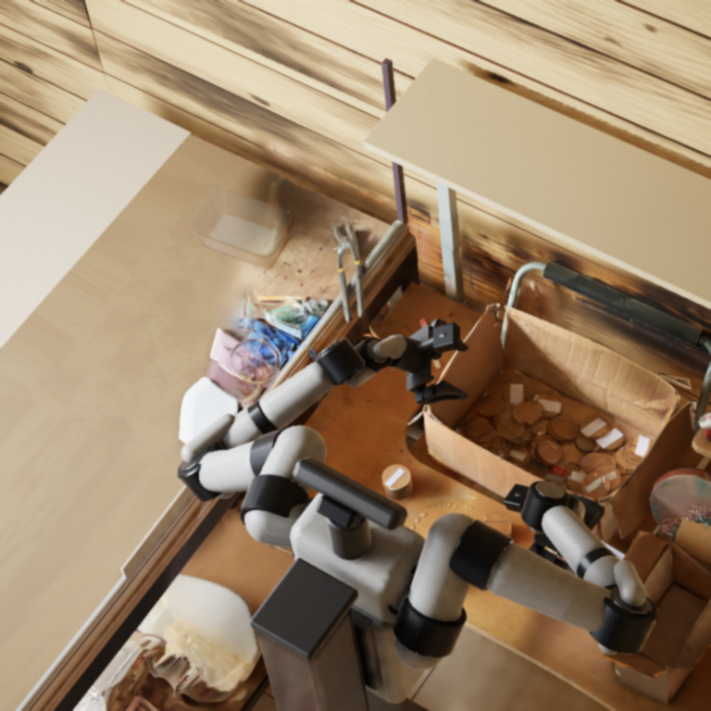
Query: Depth of the clear plastic tub at (263, 236) from the viewer? [m]
Result: 3.91
Query: what depth is the cardboard box at (601, 374) at
[m]
Result: 3.72
Query: What is the direct line distance between the clear plastic tub at (263, 236) and the cardboard box at (601, 374)? [m]
Result: 0.69
Query: What's the camera depth reading for the spot at pixel (225, 640)? [m]
Result: 4.07
Query: Any idea how far the spot at pixel (519, 143) is from the spot at pixel (666, 87)? [m]
Result: 0.26
